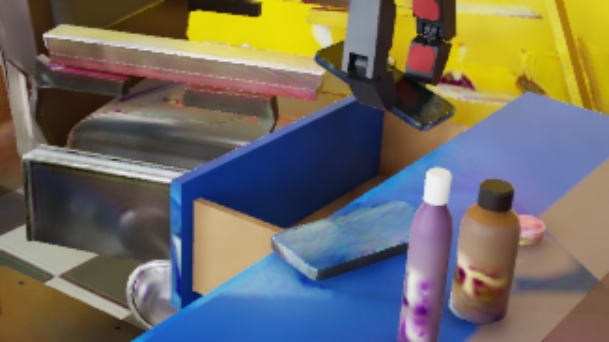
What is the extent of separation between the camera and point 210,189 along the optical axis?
4.141 feet

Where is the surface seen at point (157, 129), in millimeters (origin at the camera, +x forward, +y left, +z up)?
(1781, 217, 61)

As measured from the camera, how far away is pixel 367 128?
150.9 centimetres

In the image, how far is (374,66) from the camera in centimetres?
125.0

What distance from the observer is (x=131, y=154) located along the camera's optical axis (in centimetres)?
175.2

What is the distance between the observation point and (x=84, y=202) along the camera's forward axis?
173.8cm

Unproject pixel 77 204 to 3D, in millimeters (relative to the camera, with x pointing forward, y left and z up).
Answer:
(1744, 329, -50)

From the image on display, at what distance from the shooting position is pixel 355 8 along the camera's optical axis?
1246mm

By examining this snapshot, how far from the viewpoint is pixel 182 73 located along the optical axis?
1639 mm

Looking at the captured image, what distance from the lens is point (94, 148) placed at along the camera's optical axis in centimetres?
177.2

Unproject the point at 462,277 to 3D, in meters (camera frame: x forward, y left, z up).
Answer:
(0.952, -0.130, -0.088)

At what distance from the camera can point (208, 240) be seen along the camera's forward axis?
1.250 meters
